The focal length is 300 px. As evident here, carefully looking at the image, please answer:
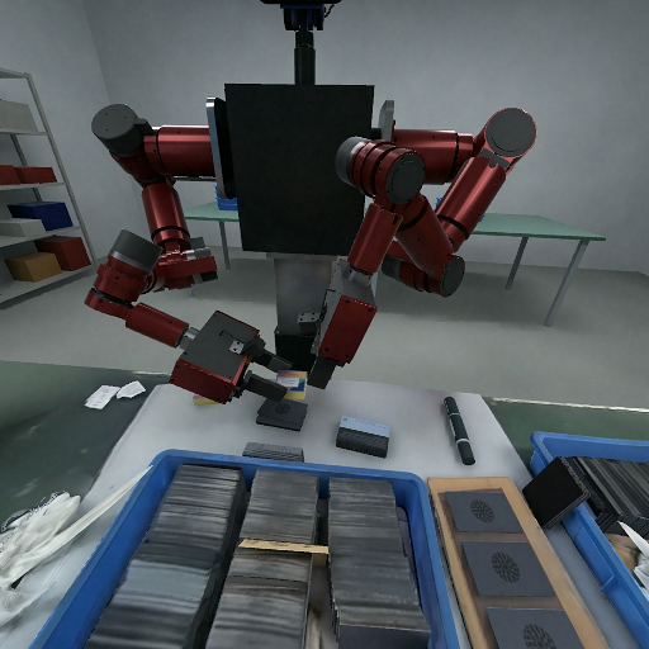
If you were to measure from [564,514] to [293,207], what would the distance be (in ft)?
2.242

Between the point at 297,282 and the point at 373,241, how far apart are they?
421 millimetres

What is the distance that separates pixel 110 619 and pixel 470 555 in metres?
0.388

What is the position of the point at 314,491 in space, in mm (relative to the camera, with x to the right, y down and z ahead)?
(-12, 217, 385)

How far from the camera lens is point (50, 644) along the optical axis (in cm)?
25.9

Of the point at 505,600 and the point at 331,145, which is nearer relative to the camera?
the point at 505,600

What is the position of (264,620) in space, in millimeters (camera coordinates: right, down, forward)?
(-56, 277, 276)

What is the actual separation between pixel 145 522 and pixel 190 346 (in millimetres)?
229

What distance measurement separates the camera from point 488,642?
30.2 centimetres

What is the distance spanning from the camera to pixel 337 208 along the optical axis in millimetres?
643

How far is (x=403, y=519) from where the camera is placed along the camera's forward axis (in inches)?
15.78

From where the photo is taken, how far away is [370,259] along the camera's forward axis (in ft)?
1.182

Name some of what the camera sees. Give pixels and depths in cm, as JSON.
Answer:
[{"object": "colourful small box", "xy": [299, 384], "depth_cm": 48.3}]

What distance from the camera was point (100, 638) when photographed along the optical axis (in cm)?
26.5

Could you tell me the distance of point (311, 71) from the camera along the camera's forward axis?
593mm

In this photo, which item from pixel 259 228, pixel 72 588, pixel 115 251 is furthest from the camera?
pixel 259 228

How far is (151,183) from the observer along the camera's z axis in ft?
2.434

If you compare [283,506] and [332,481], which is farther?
[332,481]
